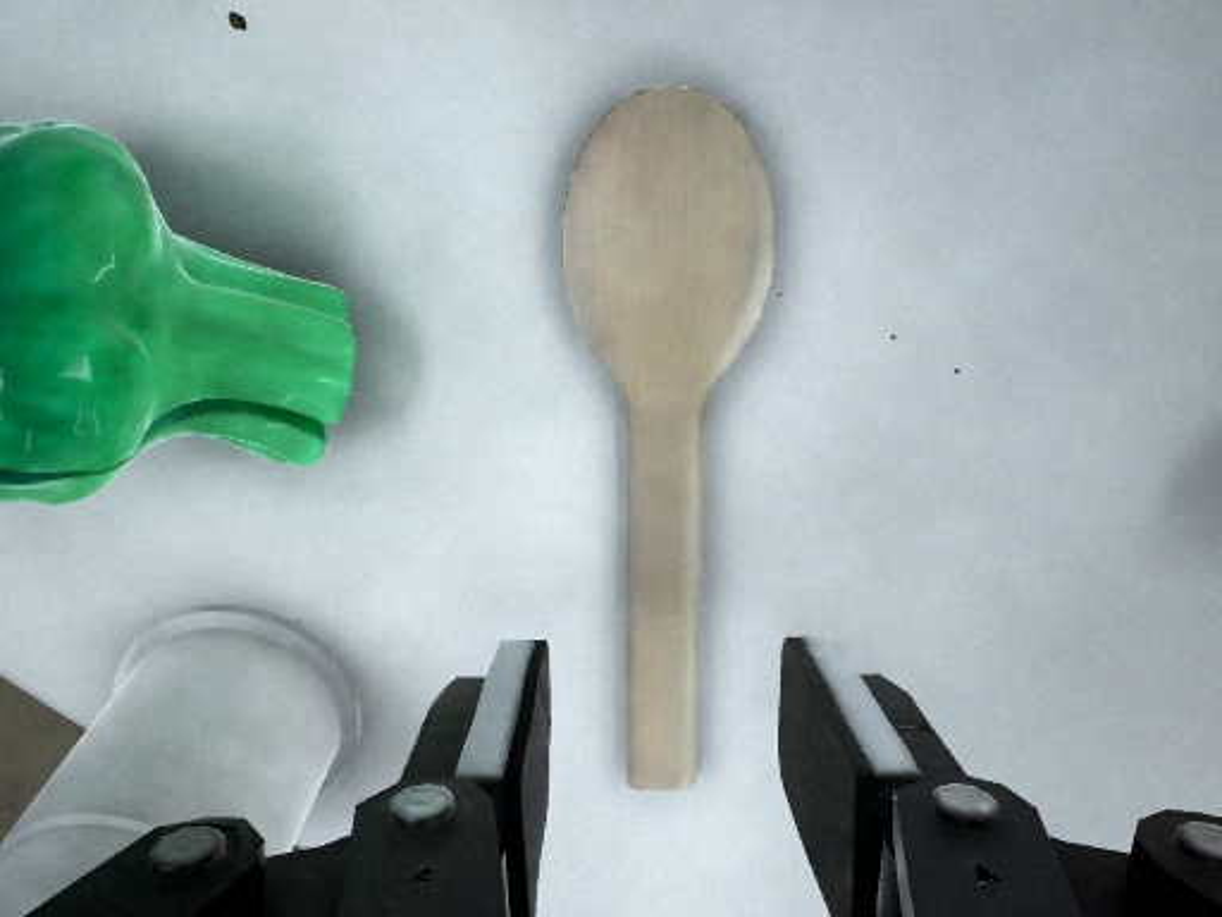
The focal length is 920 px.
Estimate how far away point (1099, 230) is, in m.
0.145
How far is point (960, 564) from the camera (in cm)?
16.8
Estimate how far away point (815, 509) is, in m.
0.164
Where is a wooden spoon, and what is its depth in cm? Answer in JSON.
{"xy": [700, 251], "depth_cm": 14.4}
